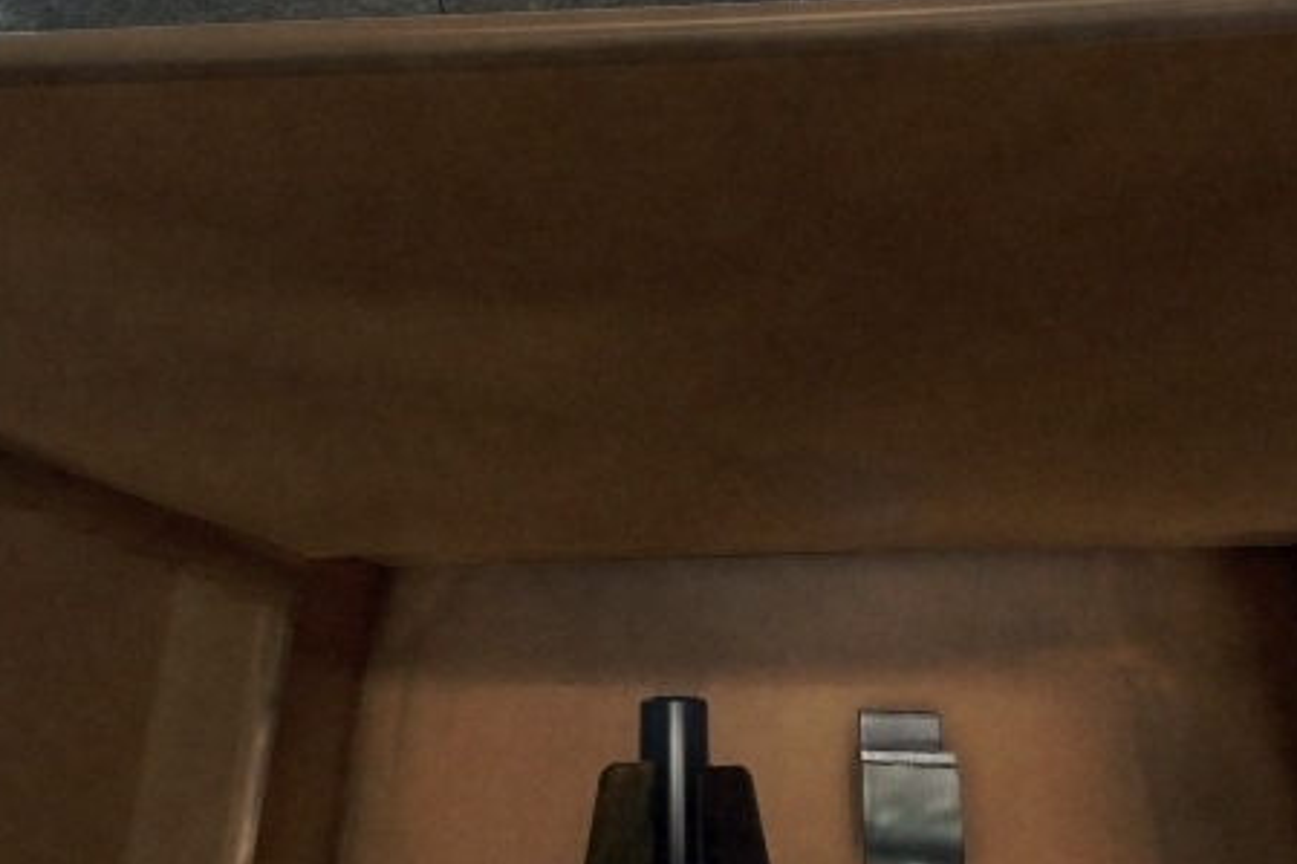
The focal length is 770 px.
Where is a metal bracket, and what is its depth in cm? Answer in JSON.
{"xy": [905, 833], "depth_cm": 24.8}
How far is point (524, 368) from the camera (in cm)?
11.6
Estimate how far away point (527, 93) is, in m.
0.07
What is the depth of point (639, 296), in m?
0.10
